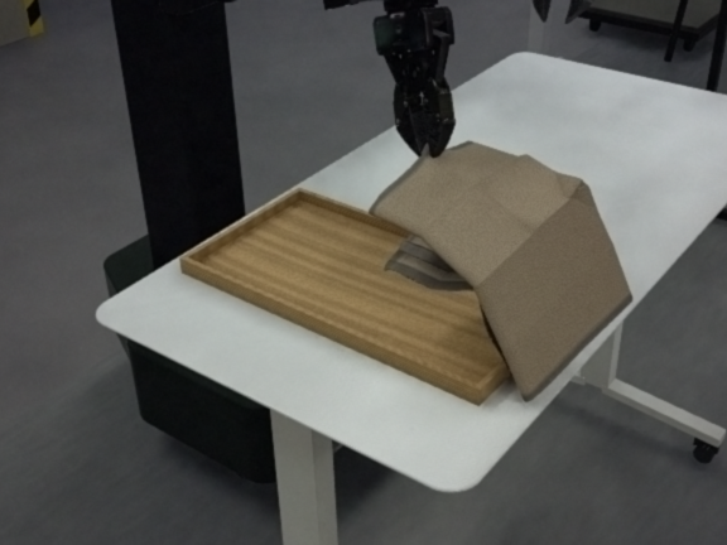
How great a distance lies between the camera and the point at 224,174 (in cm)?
215.1

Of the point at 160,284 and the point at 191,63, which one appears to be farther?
the point at 191,63

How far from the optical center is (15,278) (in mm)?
2888

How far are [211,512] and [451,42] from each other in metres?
1.281

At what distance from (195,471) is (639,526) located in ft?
3.120

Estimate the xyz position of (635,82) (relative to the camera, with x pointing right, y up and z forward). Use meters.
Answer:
(0.536, 0.374, 1.993)

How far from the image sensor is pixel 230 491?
2.170 metres

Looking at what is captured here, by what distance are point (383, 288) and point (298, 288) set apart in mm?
116

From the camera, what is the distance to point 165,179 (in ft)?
7.001

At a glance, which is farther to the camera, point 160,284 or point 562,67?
point 562,67

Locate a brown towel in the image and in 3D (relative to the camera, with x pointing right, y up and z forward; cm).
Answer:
(533, 314), at (19.4, -4.8, 115.8)

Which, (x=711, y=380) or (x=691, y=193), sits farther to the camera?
(x=711, y=380)

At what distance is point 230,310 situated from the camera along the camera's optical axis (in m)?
1.364

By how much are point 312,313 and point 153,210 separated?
39.48 inches

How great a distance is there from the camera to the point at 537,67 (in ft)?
6.803

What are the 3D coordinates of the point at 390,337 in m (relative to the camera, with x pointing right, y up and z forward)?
(0.035, -0.083, 1.291)

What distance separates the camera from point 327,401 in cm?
119.9

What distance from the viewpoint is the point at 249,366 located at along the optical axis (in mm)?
1261

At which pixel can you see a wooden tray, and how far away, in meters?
(489,385), 1.189 meters
